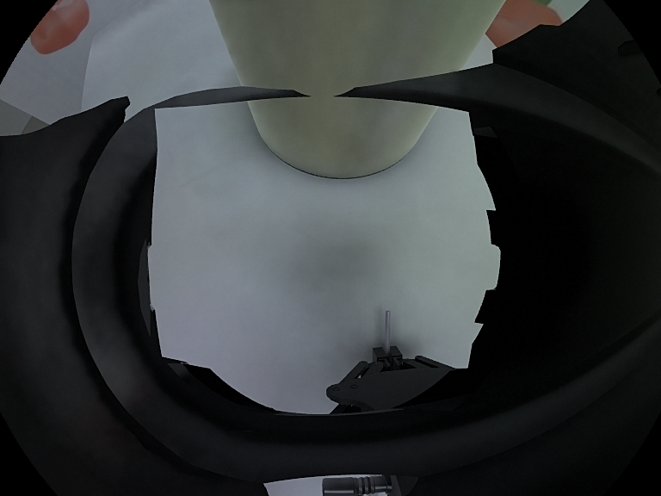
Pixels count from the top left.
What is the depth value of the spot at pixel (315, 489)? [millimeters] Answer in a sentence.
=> The z-distance from the camera to the spot at pixel (315, 489) is 193 millimeters.
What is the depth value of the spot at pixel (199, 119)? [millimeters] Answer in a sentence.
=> The z-distance from the camera to the spot at pixel (199, 119) is 209 millimeters.
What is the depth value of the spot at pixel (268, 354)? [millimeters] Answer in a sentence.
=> The z-distance from the camera to the spot at pixel (268, 354) is 201 millimeters.
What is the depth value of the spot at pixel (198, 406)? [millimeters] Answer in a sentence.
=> The z-distance from the camera to the spot at pixel (198, 406) is 15 millimeters.
